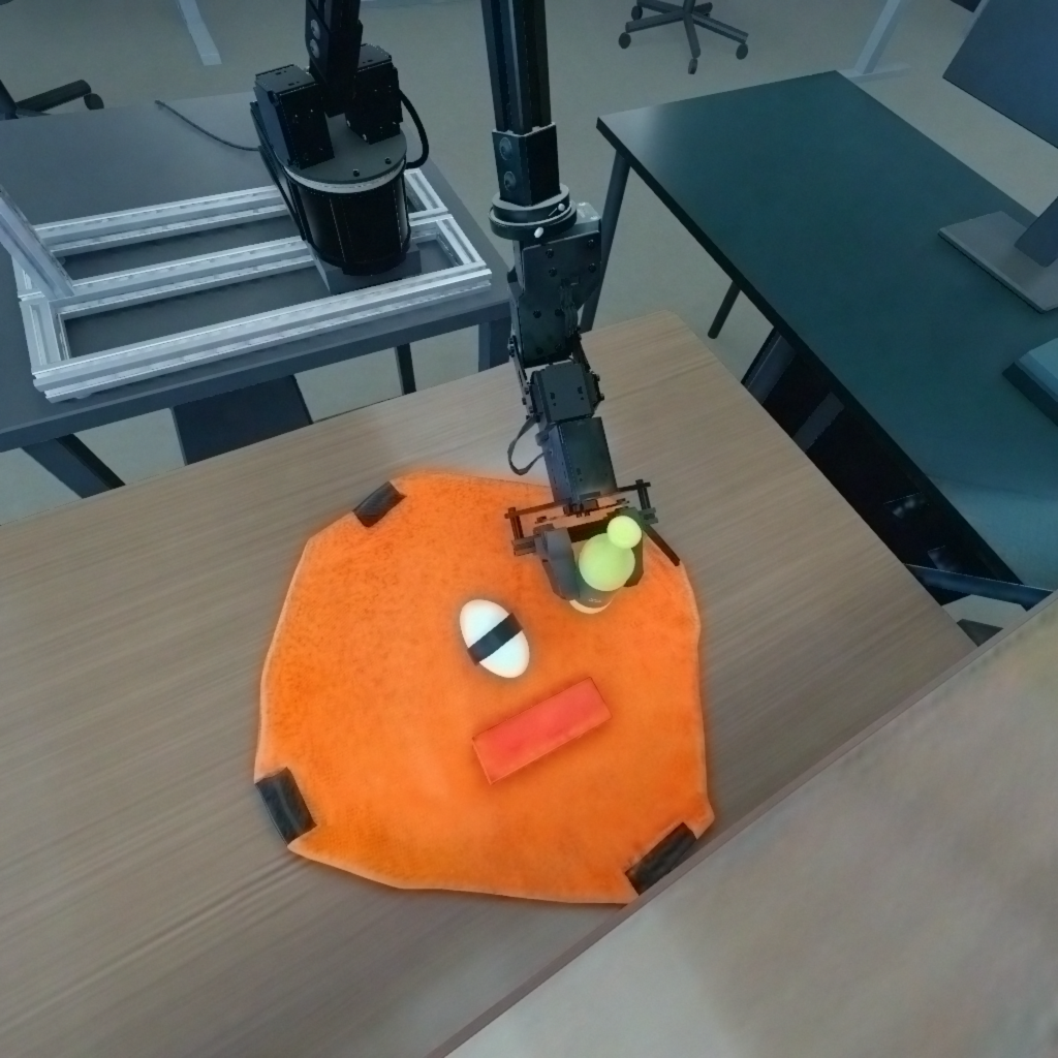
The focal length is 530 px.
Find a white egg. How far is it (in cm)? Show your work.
Position in the image: (485, 630)
Edges: (486, 600), (503, 676)
Apparent size = sqrt((503 - 486)^2 + (676 - 600)^2) = 78 px
Physical size: about 5.0 cm
Depth = focal length * physical size / apparent size = 530 * 5.0 / 78 = 34.0 cm
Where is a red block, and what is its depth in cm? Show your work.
Position in the image: (498, 741)
Edges: (480, 762), (601, 696)
Apparent size = sqrt((601 - 480)^2 + (762 - 696)^2) = 138 px
Physical size: about 8.6 cm
Depth = focal length * physical size / apparent size = 530 * 8.6 / 138 = 33.0 cm
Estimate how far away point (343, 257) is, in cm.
45.2
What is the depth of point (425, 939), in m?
0.290
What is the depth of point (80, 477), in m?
0.481
